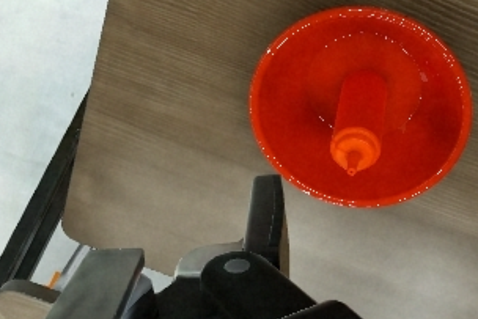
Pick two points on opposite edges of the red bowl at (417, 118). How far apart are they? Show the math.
True span ≈ 16.0 cm
Edge pixels: (248, 106), (472, 106)
Apparent span = 472 - 248 = 224 px
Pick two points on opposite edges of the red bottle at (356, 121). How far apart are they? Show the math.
True span ≈ 3.3 cm
Edge pixels: (336, 118), (383, 126)
Apparent span = sqrt((383 - 336)^2 + (126 - 118)^2) = 48 px
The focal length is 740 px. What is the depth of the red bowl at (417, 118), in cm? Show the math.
Distance = focal length * true span / apparent span = 740 * 16.0 / 224 = 52.9 cm
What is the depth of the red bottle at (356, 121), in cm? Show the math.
Distance = focal length * true span / apparent span = 740 * 3.3 / 48 = 50.9 cm
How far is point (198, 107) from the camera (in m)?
0.605
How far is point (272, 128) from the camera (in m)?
0.557
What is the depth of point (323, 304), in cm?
10.2
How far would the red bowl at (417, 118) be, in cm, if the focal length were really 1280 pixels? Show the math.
Distance = focal length * true span / apparent span = 1280 * 16.0 / 224 = 91.4 cm
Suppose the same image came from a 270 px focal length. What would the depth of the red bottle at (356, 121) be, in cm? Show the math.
Distance = focal length * true span / apparent span = 270 * 3.3 / 48 = 18.6 cm
